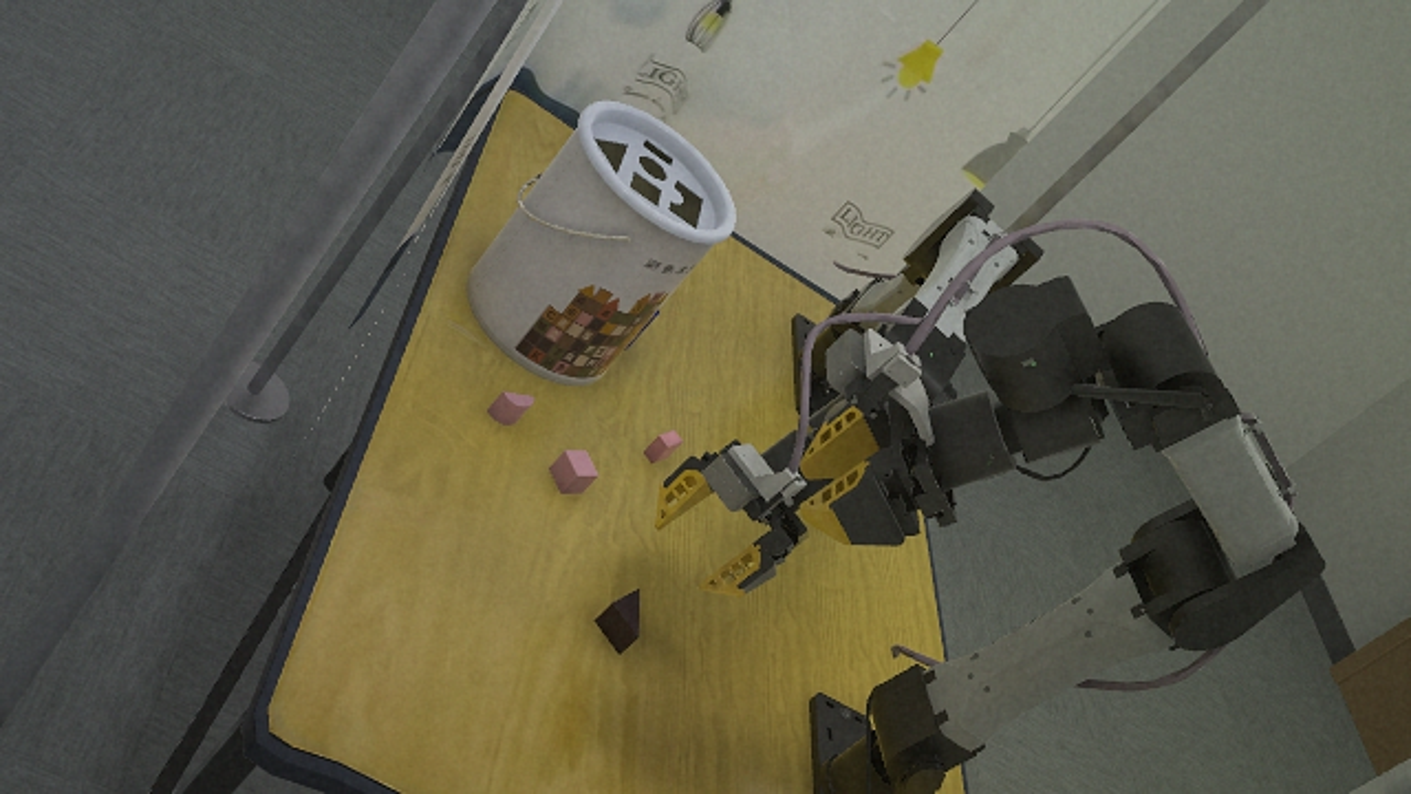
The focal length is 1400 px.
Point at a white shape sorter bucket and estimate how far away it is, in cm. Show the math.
Position in the image: (547, 281)
Opposite edges: (511, 215), (641, 328)
Apparent size = √((641 - 511)² + (328 - 215)²) = 172 px
Actual size ≈ 16.6 cm
Depth = focal length · actual size / apparent size = 1400 · 16.6 / 172 = 135.1 cm
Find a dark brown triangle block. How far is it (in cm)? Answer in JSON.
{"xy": [616, 627], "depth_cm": 118.5}
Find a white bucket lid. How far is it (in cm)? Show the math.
Position in the image: (629, 133)
Opposite edges: (584, 109), (729, 234)
Apparent size = √((729 - 584)² + (234 - 109)²) = 191 px
Actual size ≈ 17.8 cm
Depth = focal length · actual size / apparent size = 1400 · 17.8 / 191 = 130.5 cm
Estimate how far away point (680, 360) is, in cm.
156.3
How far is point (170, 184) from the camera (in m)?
2.379
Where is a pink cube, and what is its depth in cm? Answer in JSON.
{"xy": [578, 466], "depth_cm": 127.5}
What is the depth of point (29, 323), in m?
1.998
